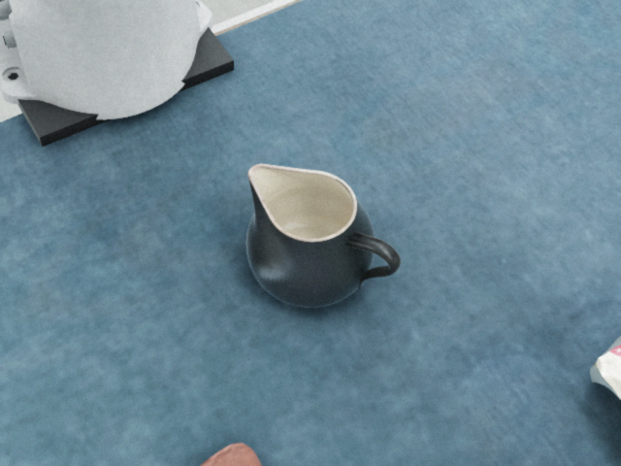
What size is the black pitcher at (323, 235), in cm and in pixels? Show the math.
Real size ≈ 9.3 cm
Edges: (322, 306), (324, 171)
Apparent size = √((324 − 322)² + (306 − 171)²) = 135 px
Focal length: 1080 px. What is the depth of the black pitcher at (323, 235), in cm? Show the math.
Depth = focal length × real size / apparent size = 1080 × 9.3 / 135 = 74.4 cm
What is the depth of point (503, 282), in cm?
77.8
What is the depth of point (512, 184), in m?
0.83
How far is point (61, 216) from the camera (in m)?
0.81
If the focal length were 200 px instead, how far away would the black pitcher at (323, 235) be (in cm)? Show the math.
Depth = focal length × real size / apparent size = 200 × 9.3 / 135 = 13.8 cm
